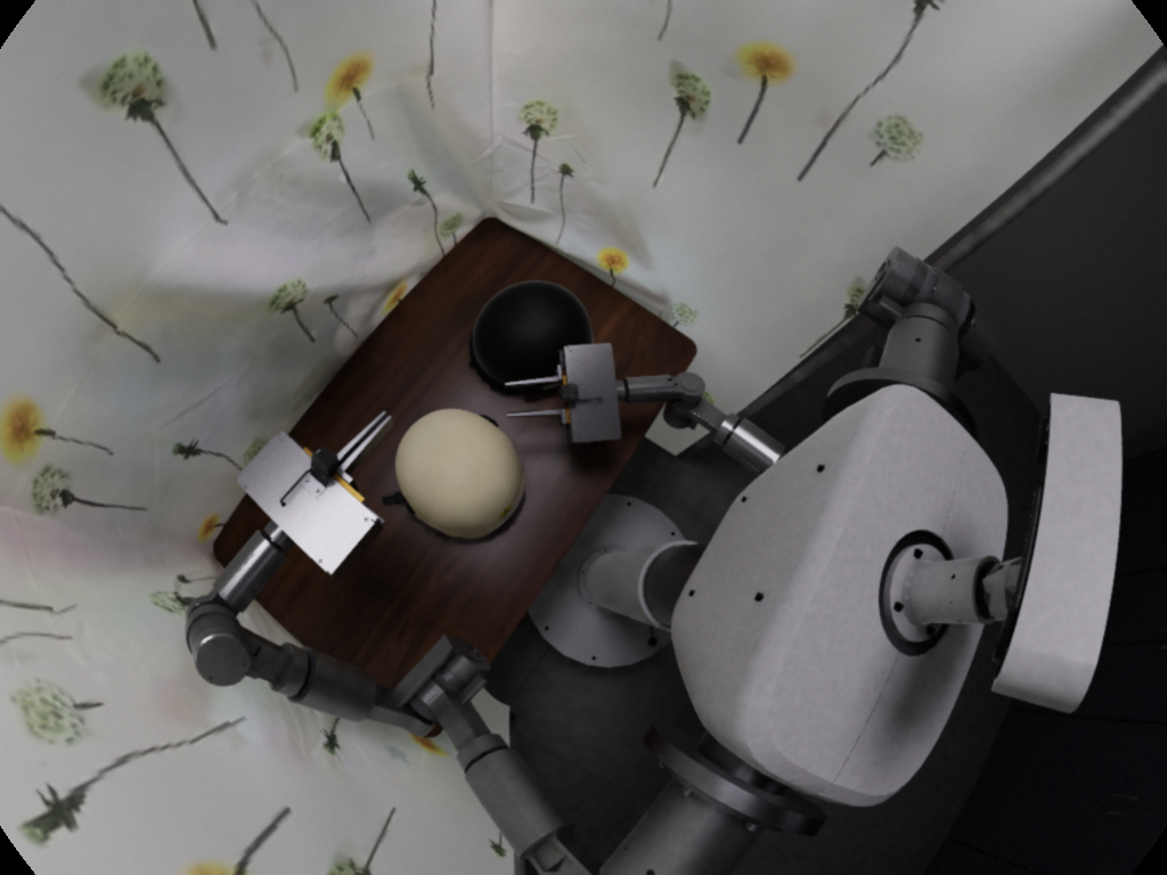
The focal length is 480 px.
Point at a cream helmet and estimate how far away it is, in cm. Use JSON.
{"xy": [483, 472], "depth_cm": 76.4}
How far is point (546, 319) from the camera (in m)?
0.84
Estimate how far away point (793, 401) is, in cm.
191.3
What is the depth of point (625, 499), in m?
1.41
